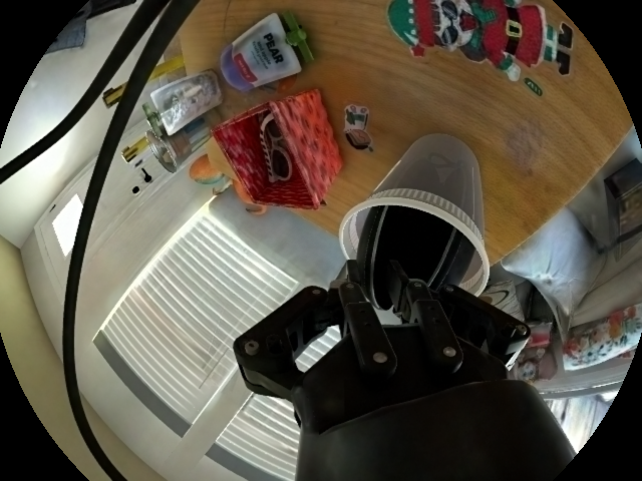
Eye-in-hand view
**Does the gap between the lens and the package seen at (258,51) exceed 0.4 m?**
no

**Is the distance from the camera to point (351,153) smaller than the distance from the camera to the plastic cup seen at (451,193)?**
no

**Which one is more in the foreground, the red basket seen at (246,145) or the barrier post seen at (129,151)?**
the red basket

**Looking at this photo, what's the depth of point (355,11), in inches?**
roughly 5.4 in

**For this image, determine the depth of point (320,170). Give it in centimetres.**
roughly 25.5 cm

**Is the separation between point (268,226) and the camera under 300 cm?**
yes

